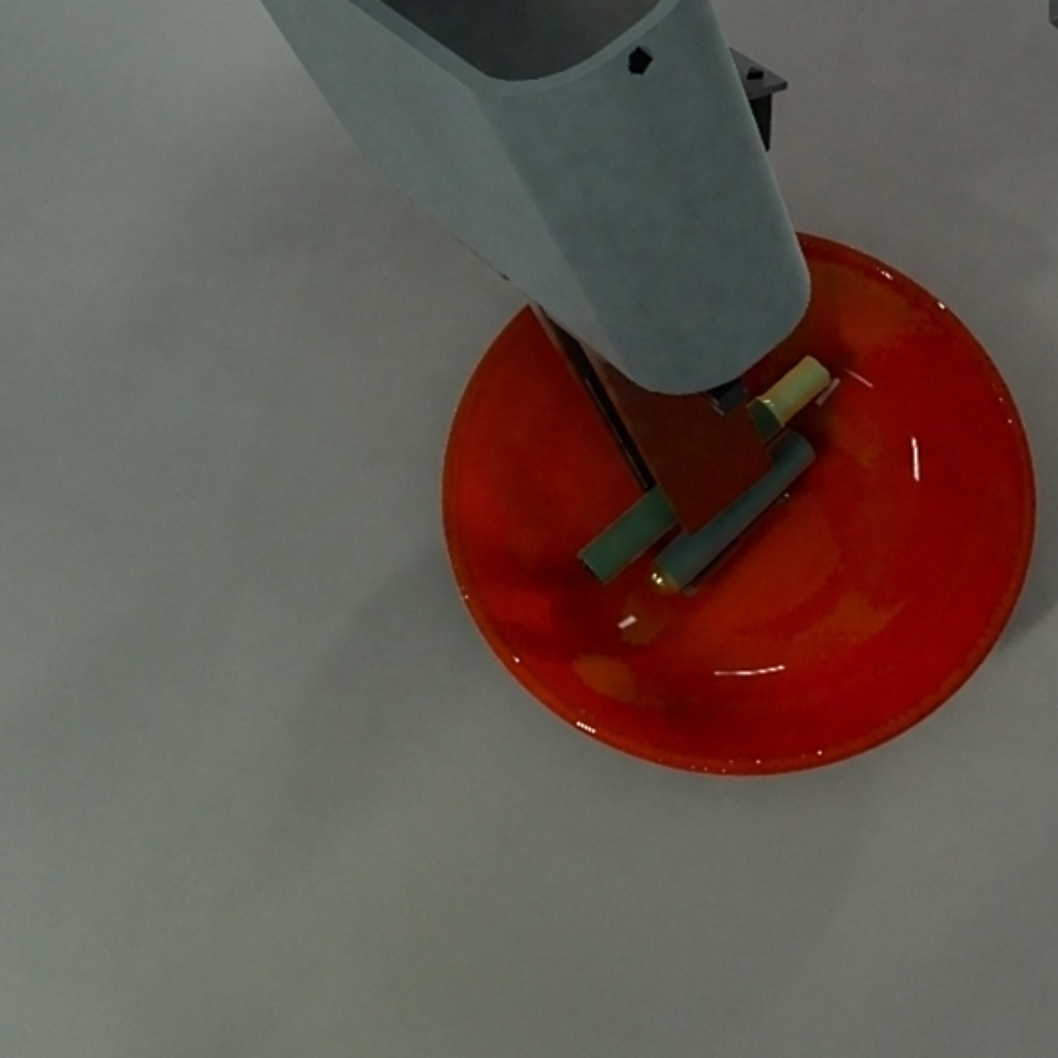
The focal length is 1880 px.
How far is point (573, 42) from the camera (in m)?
0.324
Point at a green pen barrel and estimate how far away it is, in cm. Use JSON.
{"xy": [602, 558], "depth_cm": 49.7}
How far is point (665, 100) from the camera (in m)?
0.331
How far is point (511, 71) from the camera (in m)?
0.325
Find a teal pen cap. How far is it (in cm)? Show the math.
Position in the image: (721, 529)
Edge pixels: (657, 594), (809, 444)
Apparent span = sqrt((809 - 657)^2 + (594 - 444)^2) = 214 px
Physical span: about 6.0 cm
Distance = focal length * physical span / apparent span = 1880 * 6.0 / 214 = 52.7 cm
